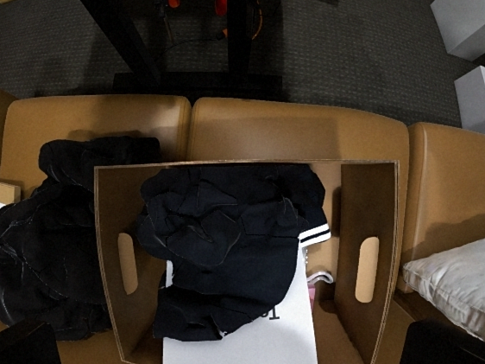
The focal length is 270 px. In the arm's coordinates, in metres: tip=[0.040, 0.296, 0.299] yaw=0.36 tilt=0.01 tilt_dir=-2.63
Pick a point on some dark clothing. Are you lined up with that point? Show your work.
Dark clothing: pixel (257, 236)
Spot straight below the gripper: (230, 231)
Offset right in the picture ≈ 0.041 m
Offset up in the picture ≈ -0.012 m
Picture right, in the arm's axes = (cos(yaw), sin(yaw)) = (cos(0.36), sin(0.36)) = (0.936, 0.352)
Picture up, in the arm's axes = (-sin(yaw), cos(yaw)) = (-0.352, 0.936)
Move = offset right × picture right + offset up × picture up = 0.041 × (0.936, 0.352) + (-0.012) × (-0.352, 0.936) = (0.043, 0.003) m
New position = tip + move = (0.040, 0.296) + (0.043, 0.003) = (0.083, 0.299) m
Distance to move = √(0.043² + 0.003²) = 0.043 m
Lined up (within 0.02 m)? 0.043 ≥ 0.02, so no
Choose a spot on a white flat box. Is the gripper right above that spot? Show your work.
White flat box: pixel (281, 333)
Spot straight below the gripper: (230, 231)
Offset right in the picture ≈ 0.075 m
Offset up in the picture ≈ -0.155 m
Picture right, in the arm's axes = (cos(yaw), sin(yaw)) = (cos(0.36), sin(0.36)) = (0.936, 0.352)
Picture up, in the arm's axes = (-sin(yaw), cos(yaw)) = (-0.352, 0.936)
Move = offset right × picture right + offset up × picture up = 0.075 × (0.936, 0.352) + (-0.155) × (-0.352, 0.936) = (0.125, -0.119) m
New position = tip + move = (0.040, 0.296) + (0.125, -0.119) = (0.165, 0.177) m
Distance to move = √(0.125² + (-0.119)²) = 0.173 m
Lined up (within 0.02 m)? 0.173 ≥ 0.02, so no
